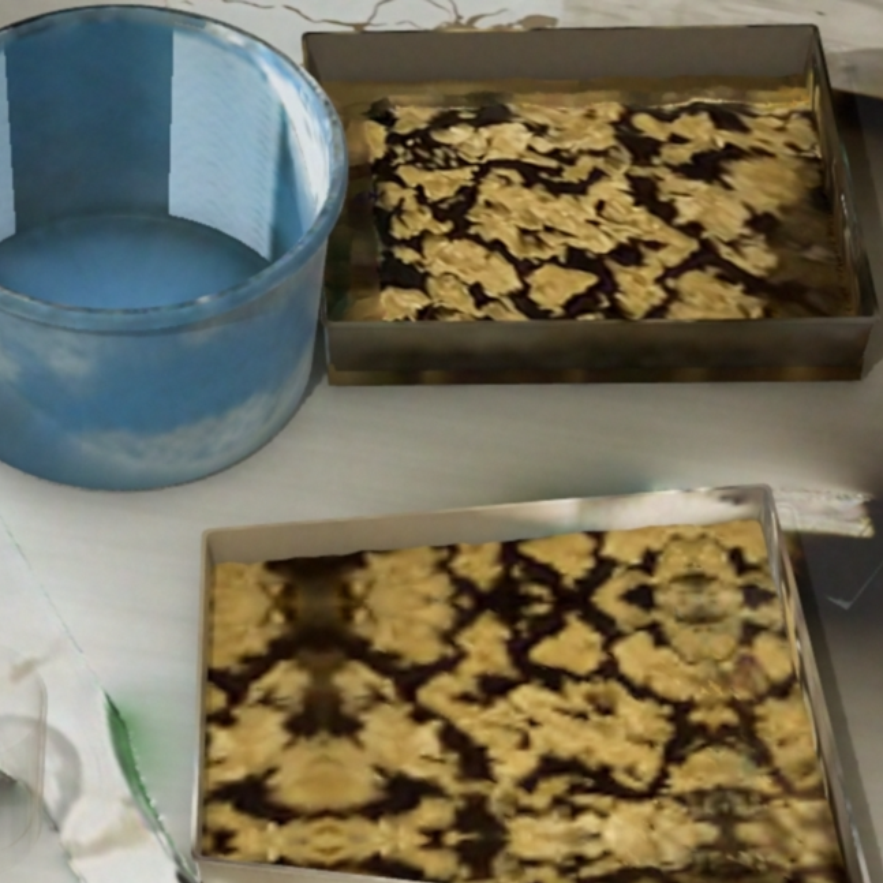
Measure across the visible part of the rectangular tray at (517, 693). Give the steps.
Actual size ≈ 34.3 cm
Edge pixels: (195, 711), (832, 733)
Apparent size = sqrt((832 - 195)^2 + (733 - 711)^2) = 637 px
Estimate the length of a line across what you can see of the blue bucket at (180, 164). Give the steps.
Actual size ≈ 28.3 cm
Edge pixels: (119, 4), (119, 489)
Apparent size = 489 - 4 = 485 px
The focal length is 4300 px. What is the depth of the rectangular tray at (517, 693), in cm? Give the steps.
Distance = focal length * actual size / apparent size = 4300 * 34.3 / 637 = 231.5 cm
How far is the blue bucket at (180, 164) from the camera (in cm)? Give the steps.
Distance = focal length * actual size / apparent size = 4300 * 28.3 / 485 = 250.9 cm
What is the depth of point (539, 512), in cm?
239.1
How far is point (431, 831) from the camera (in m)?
2.27
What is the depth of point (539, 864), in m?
2.25
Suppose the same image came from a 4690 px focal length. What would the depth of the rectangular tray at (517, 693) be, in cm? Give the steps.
Distance = focal length * actual size / apparent size = 4690 * 34.3 / 637 = 252.5 cm
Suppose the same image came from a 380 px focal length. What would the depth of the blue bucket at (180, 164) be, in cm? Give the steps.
Distance = focal length * actual size / apparent size = 380 * 28.3 / 485 = 22.2 cm
